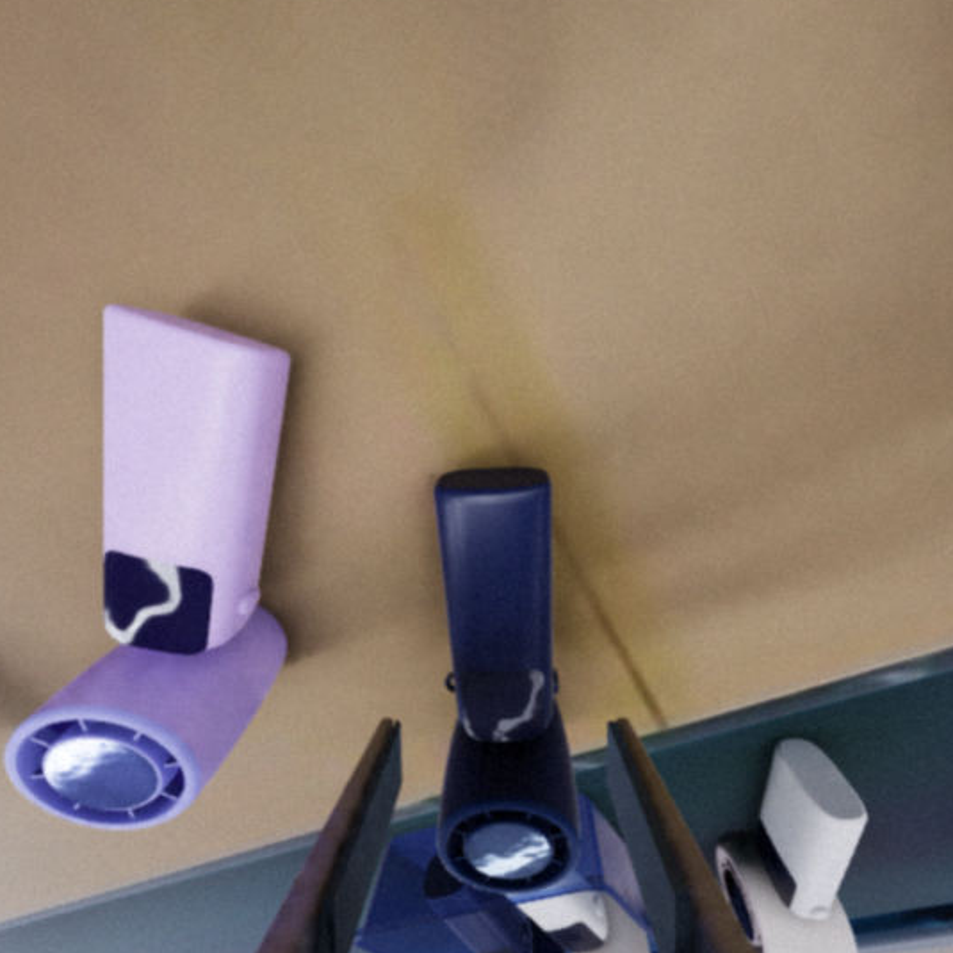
To be level with the white fan seen at 804,850, the gripper must still advance 6.5 cm.
Aiming the tool tip at the white fan seen at 804,850 without moving forward requires 16.1 cm right and 11.7 cm down.
Seen from the wrist camera, the dark blue handheld fan seen at 510,684 is offset from the fingertips by 0.2 cm right.
Looking at pixel 531,809 and pixel 626,622, the one closer to the robot's fingers is pixel 531,809.
Relative to my fingers, pixel 948,743 is on my right.
